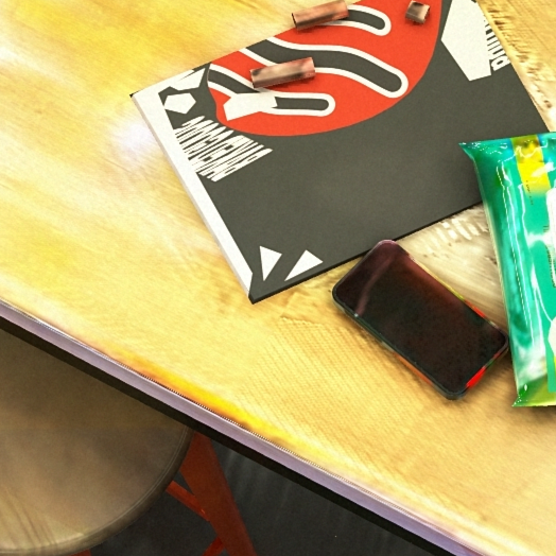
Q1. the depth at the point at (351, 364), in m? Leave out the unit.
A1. 1.75

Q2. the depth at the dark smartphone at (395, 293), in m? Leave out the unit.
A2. 1.76

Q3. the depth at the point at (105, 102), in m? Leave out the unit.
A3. 1.86

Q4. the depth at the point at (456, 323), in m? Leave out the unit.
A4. 1.75

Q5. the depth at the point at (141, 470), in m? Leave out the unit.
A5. 2.04

